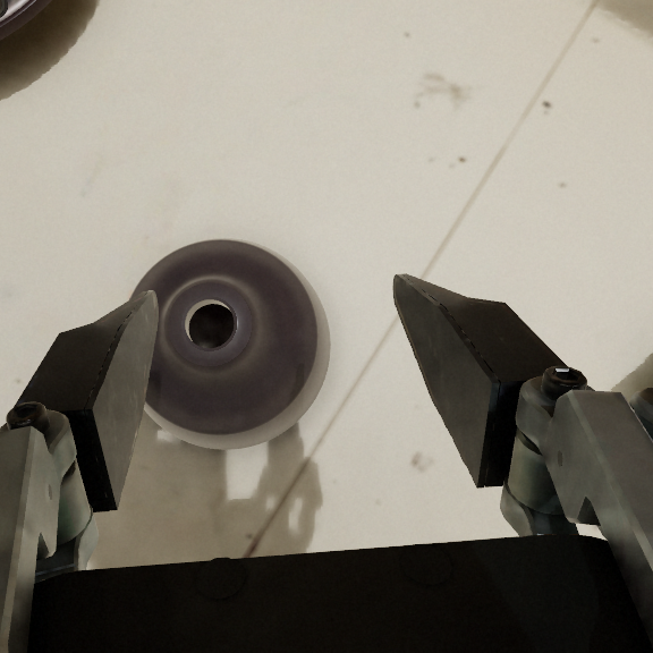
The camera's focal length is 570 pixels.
The lateral and vertical move bringing the gripper in line with the dark purple-grey funnel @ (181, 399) is 35 millimeters left and 81 millimeters down.
The dark purple-grey funnel has a depth from the camera of 242 millimeters.
For the fingertips to be even with point (316, 323), the arm must advance 98 millimeters.
For alignment with point (533, 276), the direction of travel is right.
